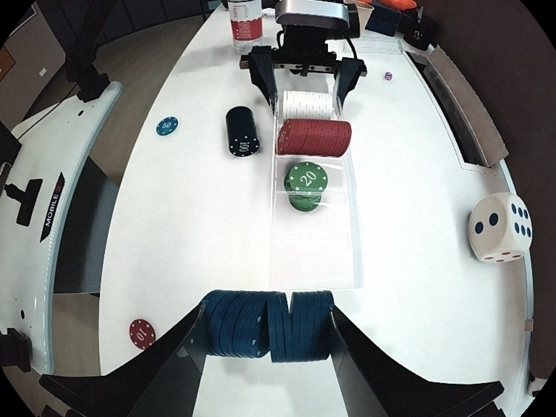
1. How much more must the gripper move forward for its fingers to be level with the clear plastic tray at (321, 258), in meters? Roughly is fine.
0.08 m
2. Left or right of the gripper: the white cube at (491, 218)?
right
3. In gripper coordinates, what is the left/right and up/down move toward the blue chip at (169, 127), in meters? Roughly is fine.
left: 0.16 m / up: 0.10 m
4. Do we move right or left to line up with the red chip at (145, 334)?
left
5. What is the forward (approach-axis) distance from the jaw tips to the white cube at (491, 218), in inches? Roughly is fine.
4 in
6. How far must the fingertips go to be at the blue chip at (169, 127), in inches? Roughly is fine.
12 in
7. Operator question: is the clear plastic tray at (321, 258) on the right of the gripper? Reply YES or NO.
YES
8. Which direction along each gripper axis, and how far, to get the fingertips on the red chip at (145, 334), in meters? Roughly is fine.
left: 0.15 m / down: 0.12 m / forward: 0.06 m
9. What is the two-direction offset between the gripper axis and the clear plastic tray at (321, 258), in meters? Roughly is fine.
right: 0.04 m / down: 0.02 m
